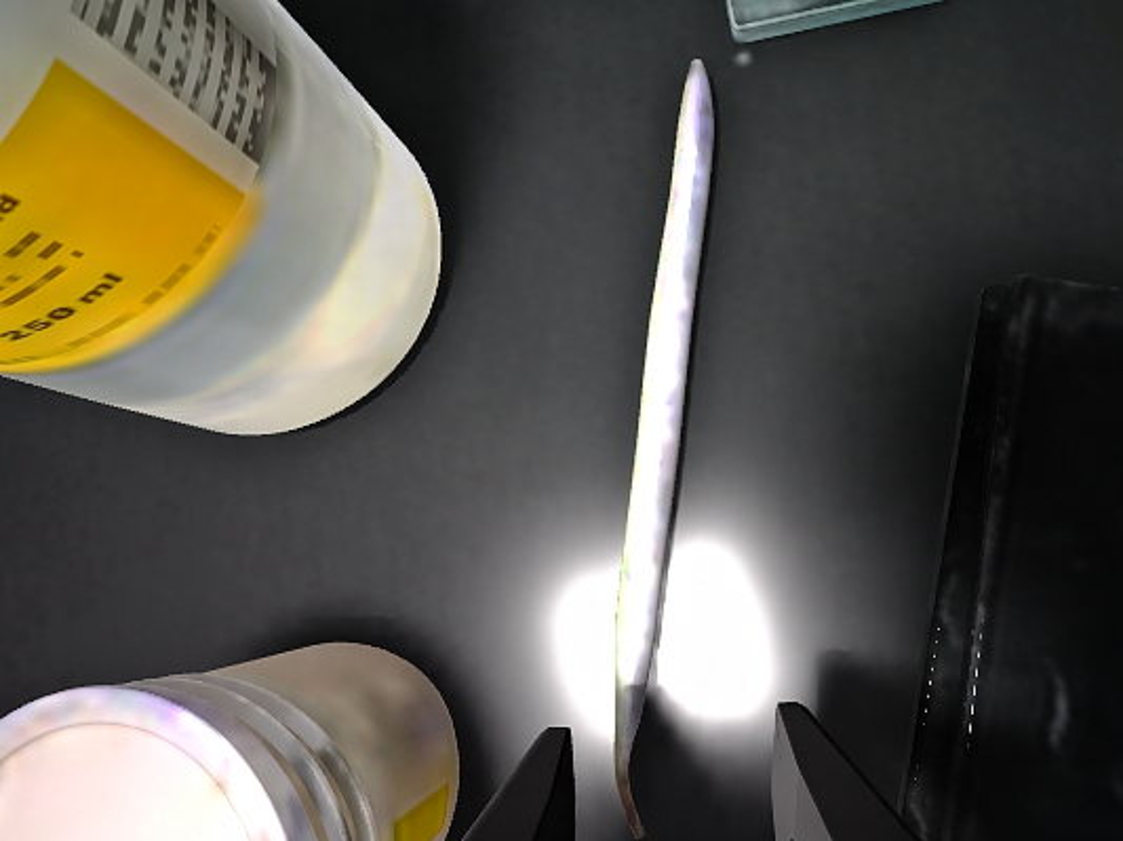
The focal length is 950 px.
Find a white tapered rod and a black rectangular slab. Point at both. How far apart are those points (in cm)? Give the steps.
White tapered rod: pixel (652, 428), depth: about 14.6 cm
Black rectangular slab: pixel (921, 799), depth: about 13.4 cm
Difference across the image: about 6.5 cm
Depth difference = 14.6 - 13.4 = 1.2 cm
Straight-line distance = sqrt(difference across the image^2 + depth difference^2) = sqrt(6.5^2 + 1.2^2) = 6.6 cm
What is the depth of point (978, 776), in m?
0.127
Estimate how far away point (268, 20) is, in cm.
10.5
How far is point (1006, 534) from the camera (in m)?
0.131
